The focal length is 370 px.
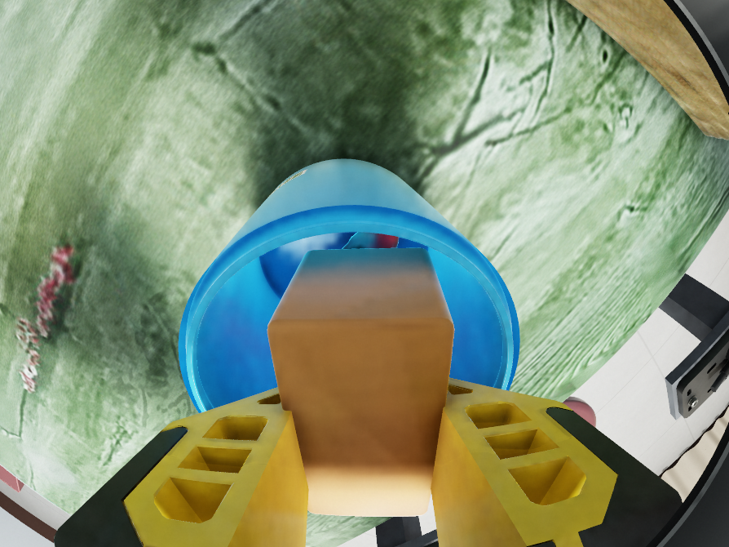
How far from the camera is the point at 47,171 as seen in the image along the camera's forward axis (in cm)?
16.5

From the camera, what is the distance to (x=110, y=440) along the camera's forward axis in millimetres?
253

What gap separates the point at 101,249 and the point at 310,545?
14.19 inches

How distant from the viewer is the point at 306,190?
0.338 ft

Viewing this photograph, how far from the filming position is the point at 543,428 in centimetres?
5.8

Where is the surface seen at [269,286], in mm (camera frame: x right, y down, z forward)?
(-52, 7, 199)

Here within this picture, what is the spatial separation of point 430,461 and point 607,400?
68.38 inches

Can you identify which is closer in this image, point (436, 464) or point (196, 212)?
point (436, 464)

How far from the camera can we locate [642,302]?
23.3 cm

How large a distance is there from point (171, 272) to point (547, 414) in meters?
0.20

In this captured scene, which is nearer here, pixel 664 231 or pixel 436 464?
pixel 436 464

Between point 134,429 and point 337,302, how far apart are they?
0.927 feet

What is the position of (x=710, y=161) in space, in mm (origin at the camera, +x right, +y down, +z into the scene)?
(270, -88, 191)

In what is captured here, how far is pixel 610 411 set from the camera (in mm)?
1380

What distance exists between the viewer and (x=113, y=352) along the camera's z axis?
217 millimetres

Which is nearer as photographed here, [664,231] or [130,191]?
[130,191]

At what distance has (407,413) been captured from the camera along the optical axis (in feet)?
0.24
